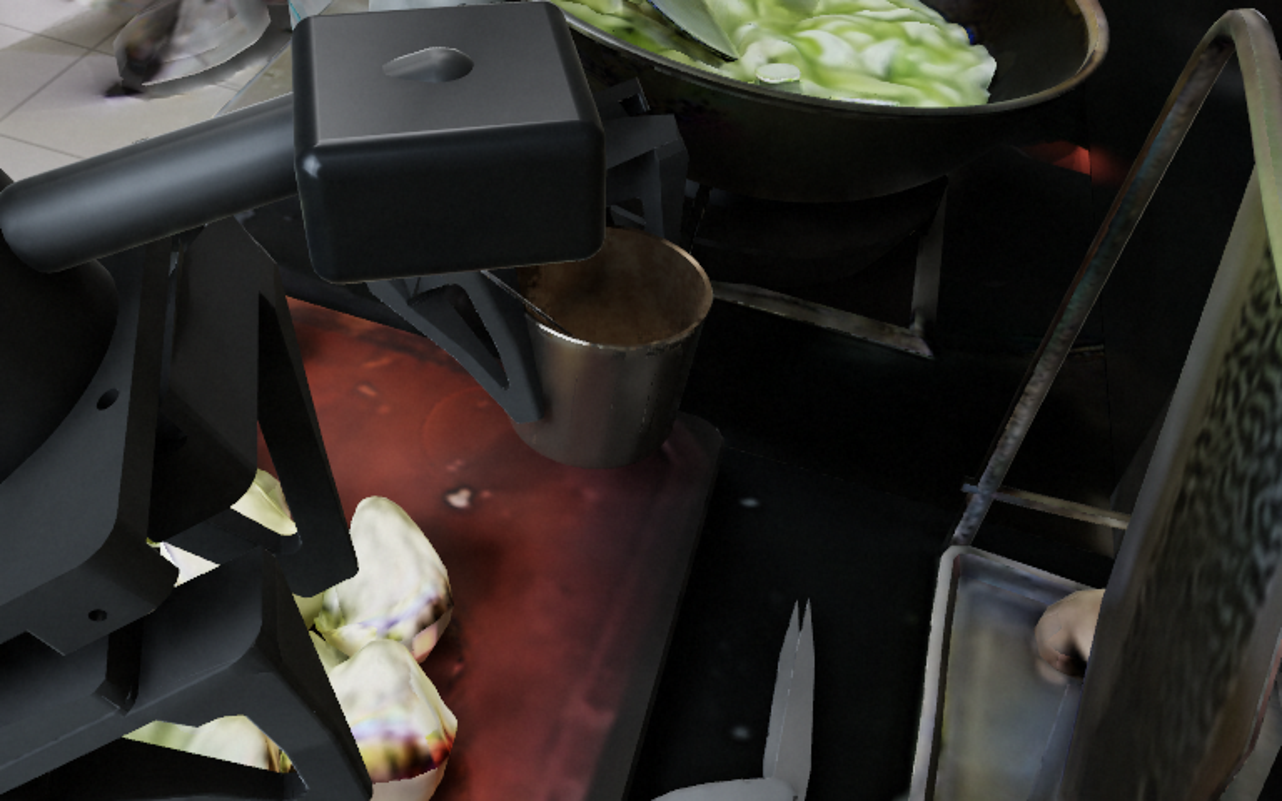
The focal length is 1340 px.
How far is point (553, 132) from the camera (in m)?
0.179
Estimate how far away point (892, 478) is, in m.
0.613
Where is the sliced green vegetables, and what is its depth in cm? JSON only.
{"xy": [810, 50], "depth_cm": 73.3}
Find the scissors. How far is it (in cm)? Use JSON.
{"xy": [795, 736], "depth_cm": 48.5}
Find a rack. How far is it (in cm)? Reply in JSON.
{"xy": [987, 656], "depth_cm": 53.8}
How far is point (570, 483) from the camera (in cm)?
54.7
